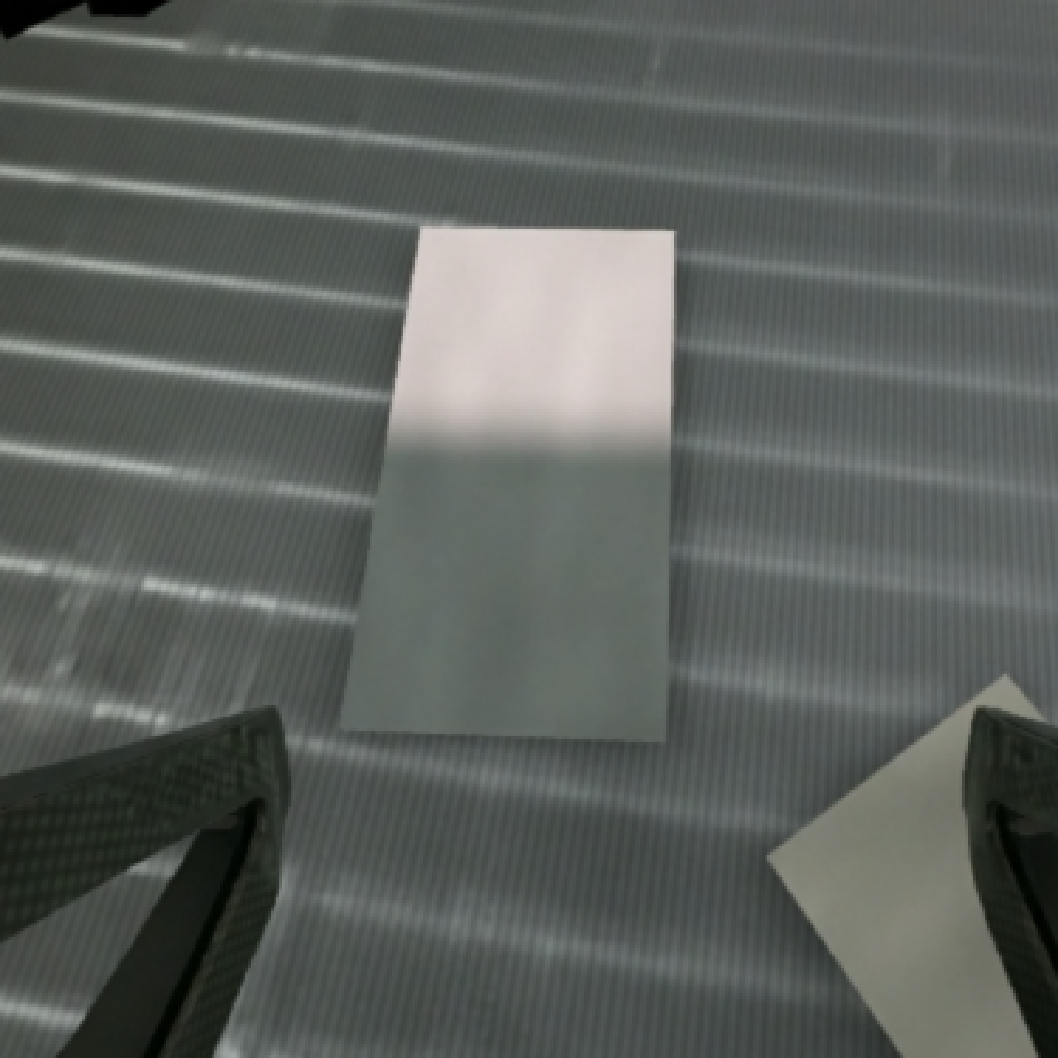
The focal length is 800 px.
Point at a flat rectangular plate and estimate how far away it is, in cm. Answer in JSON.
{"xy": [545, 382], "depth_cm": 15.6}
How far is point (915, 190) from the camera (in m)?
0.176
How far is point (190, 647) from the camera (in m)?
0.141
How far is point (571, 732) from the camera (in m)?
0.131
